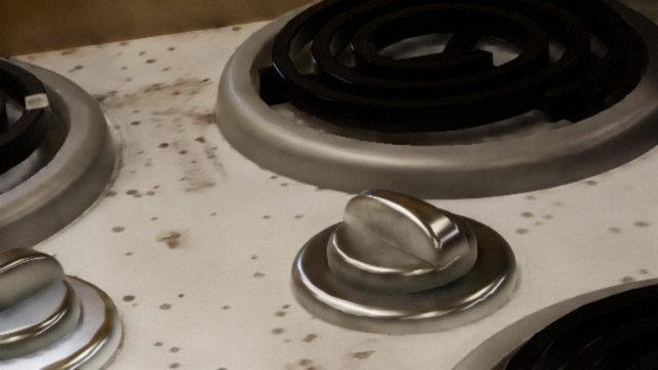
> Tell me if the stove knob @ x=434, y=254 would slide into a 5 centimetres opening without touching the sides. Return a boolean.
True
> Estimate depth: the stove knob @ x=434, y=254. Measure in cm. Round it.
43 centimetres.
